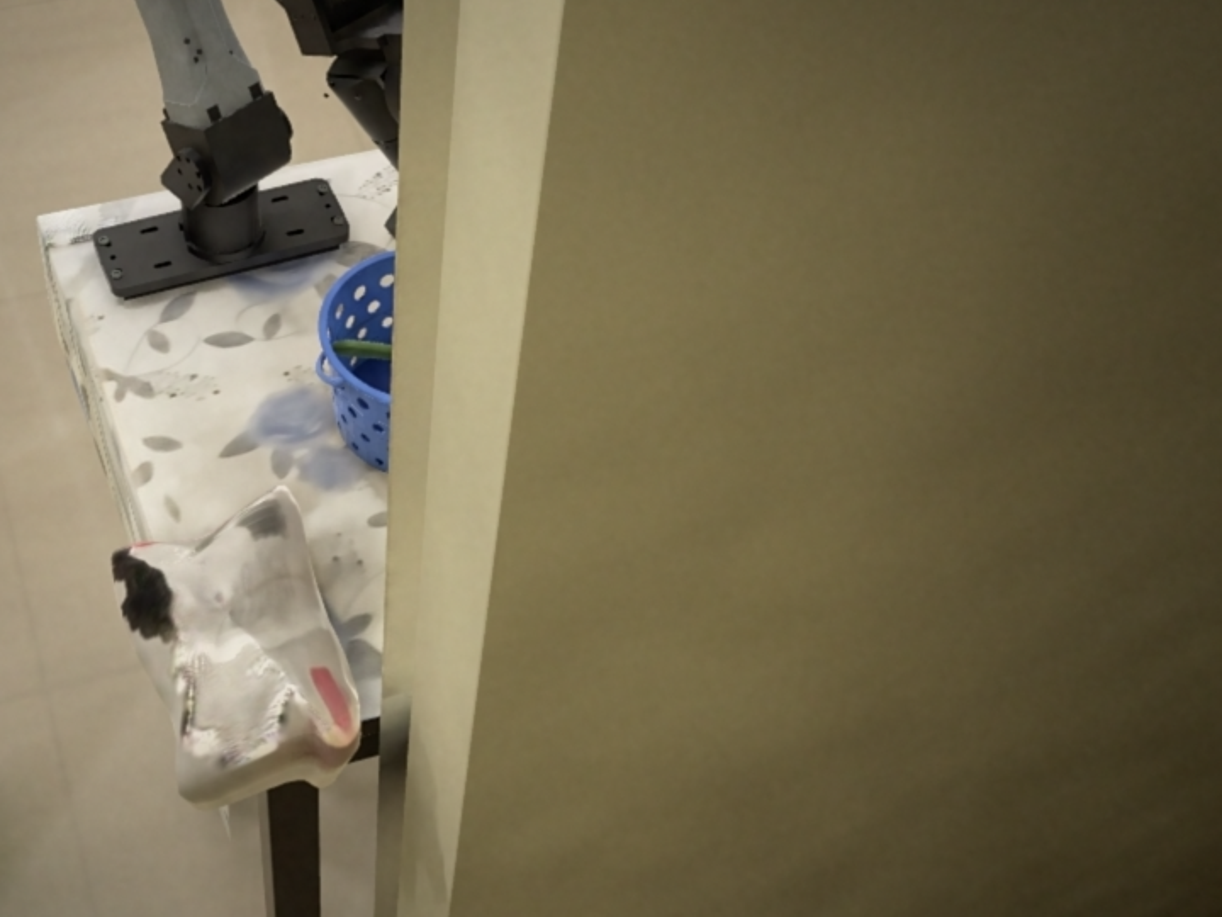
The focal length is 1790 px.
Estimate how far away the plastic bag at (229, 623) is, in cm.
125.3
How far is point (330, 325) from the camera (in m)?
1.308
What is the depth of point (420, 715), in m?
1.144
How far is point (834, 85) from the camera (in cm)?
67.8
